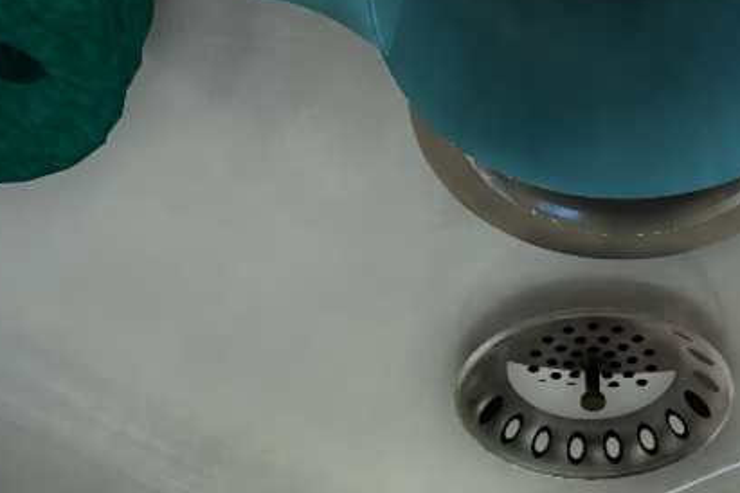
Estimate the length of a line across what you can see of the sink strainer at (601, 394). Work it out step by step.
Actual size ≈ 8.8 cm
Endpoints: (454, 394), (734, 394)
Size in the image = 734 - 454 = 280 px
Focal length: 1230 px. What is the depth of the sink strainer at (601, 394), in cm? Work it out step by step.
Distance = focal length * actual size / size in the image = 1230 * 8.8 / 280 = 38.7 cm
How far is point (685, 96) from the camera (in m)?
0.261
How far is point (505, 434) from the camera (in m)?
0.412
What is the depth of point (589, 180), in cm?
25.4
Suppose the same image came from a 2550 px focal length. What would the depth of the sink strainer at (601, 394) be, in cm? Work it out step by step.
Distance = focal length * actual size / size in the image = 2550 * 8.8 / 280 = 80.1 cm
